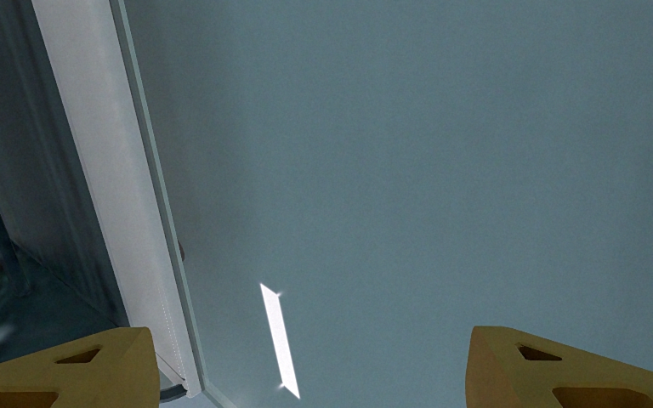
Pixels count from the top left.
Query: whats the distance gripper tips -> pixel (138, 143)
I need it in mm.
Result: 108 millimeters
Query: Where does pixel (122, 187) sit, left or right, with respect to the gripper?
Result: Left
Query: Would the hand remain short of pixel (101, 82) following a 40 millimeters forward move along its axis? (yes/no)
Result: Yes
Query: My fingers vs pixel (101, 82): how far apart, left to right? I need it in mm.
Result: Left: 59 millimeters
